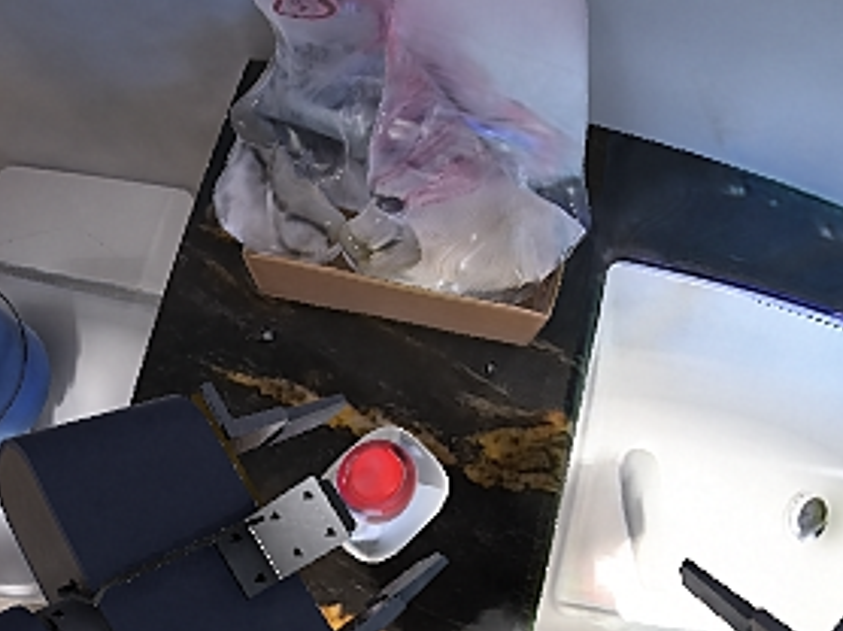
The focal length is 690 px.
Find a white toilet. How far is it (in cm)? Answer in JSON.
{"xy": [83, 247], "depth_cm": 101.9}
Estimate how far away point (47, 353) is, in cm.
98.8
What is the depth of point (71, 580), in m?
0.22
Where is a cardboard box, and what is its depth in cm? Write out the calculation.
Location: (413, 307)
Edge pixels: (257, 287), (554, 304)
Span in pixels = √((554 - 257)² + (304 - 287)²) = 297 px
True span ≈ 24.1 cm
Distance = focal length × true span / span in pixels = 690 × 24.1 / 297 = 56.0 cm
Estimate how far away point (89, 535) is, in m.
0.22
